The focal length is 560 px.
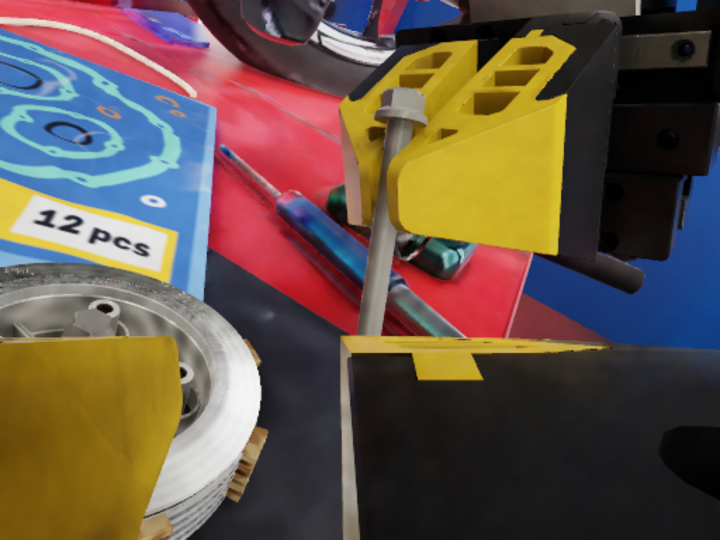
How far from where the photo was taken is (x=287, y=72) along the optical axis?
71.4cm

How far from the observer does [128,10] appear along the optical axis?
694mm

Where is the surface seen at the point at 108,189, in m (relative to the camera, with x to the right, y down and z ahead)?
(-0.143, -0.046, 0.318)

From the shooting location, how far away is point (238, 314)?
0.894 feet

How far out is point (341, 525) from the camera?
0.195 metres

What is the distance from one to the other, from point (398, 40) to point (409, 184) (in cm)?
9.5

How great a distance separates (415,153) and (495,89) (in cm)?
2.8

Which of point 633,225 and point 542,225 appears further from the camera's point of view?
point 633,225

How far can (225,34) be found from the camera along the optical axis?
2.154ft

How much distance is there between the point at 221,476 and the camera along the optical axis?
16.1 centimetres

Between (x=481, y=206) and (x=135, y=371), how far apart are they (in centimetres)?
7.5

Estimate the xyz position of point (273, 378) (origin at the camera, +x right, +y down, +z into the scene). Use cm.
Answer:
(-3.8, 4.8, 24.4)

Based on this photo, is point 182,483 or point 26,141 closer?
point 182,483

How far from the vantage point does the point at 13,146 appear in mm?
312

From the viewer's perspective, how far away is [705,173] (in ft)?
0.496

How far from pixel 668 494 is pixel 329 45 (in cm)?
76.1

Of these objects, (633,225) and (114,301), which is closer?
(633,225)
